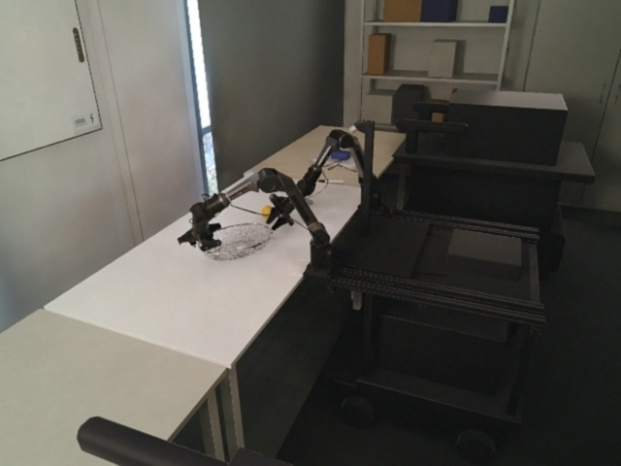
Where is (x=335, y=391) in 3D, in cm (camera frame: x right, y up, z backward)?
(10.9, -69.6, -208.7)

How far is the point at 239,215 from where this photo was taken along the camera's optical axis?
2264 mm

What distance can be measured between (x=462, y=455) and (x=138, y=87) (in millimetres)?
2266

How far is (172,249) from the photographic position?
6.470 ft

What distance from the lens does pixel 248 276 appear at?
177.6cm

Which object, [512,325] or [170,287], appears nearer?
[170,287]

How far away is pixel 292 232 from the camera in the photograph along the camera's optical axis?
209.2 cm

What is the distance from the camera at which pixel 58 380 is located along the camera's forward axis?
1327mm

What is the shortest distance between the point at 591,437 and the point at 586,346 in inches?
25.05

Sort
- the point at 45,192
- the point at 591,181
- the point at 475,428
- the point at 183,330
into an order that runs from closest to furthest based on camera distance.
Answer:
the point at 183,330 < the point at 475,428 < the point at 45,192 < the point at 591,181

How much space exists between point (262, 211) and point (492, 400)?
125.2cm

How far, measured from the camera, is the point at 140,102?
245.5 centimetres

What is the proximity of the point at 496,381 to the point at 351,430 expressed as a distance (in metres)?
0.643

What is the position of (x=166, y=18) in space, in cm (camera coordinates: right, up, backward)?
(-76.4, 113.5, -252.3)

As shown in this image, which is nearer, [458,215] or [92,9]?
[92,9]

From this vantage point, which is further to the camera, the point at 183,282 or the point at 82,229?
the point at 82,229

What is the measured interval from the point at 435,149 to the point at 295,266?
1.712 m

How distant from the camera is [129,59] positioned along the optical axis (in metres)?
2.339

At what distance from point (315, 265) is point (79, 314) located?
82.1 centimetres

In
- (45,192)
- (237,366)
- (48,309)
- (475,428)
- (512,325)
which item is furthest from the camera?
(237,366)

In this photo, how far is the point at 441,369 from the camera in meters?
1.922

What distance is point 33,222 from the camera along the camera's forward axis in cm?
200.9

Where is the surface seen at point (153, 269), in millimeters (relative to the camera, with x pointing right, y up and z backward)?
(-602, -140, -1828)
